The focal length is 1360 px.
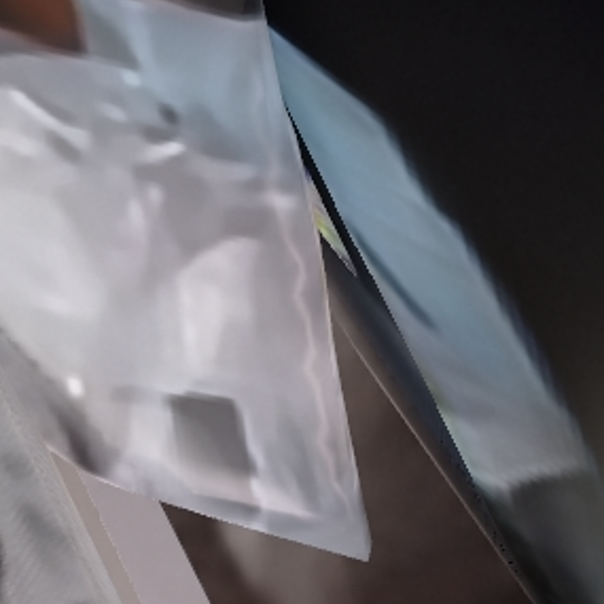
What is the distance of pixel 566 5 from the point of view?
385mm

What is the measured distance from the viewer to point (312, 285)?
17.55 inches

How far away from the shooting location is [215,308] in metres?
0.441

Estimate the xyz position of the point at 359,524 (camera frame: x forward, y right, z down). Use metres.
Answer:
(0.458, 0.019, 0.074)

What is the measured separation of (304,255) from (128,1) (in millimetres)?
99

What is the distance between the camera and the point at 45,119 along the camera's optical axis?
423 millimetres

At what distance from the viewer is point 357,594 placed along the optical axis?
926mm

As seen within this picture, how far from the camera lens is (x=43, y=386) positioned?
0.444m

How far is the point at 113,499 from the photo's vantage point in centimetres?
89.4

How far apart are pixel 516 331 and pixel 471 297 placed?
1.7 centimetres

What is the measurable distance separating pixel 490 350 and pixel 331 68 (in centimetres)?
10.0

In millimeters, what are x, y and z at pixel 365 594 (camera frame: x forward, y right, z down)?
(926, 43, 198)

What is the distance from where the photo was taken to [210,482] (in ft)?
1.476

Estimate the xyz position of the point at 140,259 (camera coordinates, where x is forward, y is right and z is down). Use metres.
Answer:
(0.436, -0.052, -0.014)

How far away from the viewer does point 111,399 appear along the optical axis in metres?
0.445
